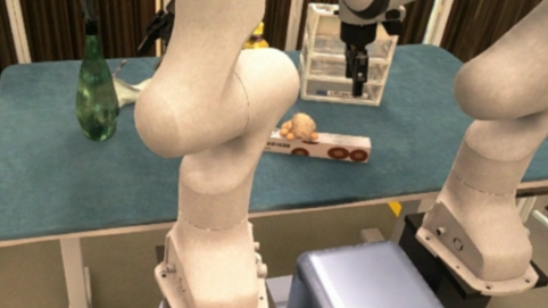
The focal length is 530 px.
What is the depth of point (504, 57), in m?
0.771
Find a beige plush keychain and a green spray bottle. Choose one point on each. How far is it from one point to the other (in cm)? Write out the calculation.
Beige plush keychain: pixel (300, 126), depth: about 118.0 cm
Green spray bottle: pixel (96, 107), depth: about 116.1 cm
Offset across the image: about 45.1 cm
Depth offset = 118.0 - 116.1 = 1.9 cm
Total distance = sqrt(offset across the image^2 + depth offset^2) = sqrt(45.1^2 + 1.9^2) = 45.1 cm
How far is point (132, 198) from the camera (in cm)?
107.1
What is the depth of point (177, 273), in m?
0.854
